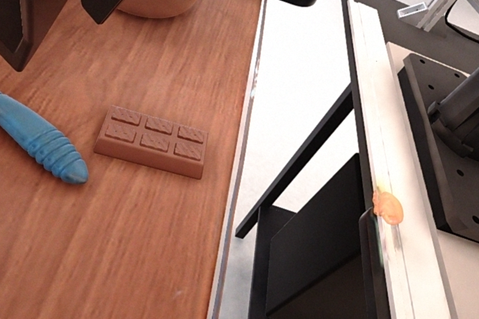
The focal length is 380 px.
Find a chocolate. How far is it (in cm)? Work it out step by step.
Location: (167, 151)
Opposite edges: (101, 128), (205, 155)
Apparent size = √((205 - 101)² + (155 - 128)²) = 107 px
True size ≈ 6.4 cm
Depth = focal length · true size / apparent size = 380 · 6.4 / 107 = 22.7 cm
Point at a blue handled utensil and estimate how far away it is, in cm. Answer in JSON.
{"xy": [63, 158], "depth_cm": 20.2}
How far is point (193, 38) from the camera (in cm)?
32.8
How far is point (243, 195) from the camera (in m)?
1.136
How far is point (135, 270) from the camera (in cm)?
19.2
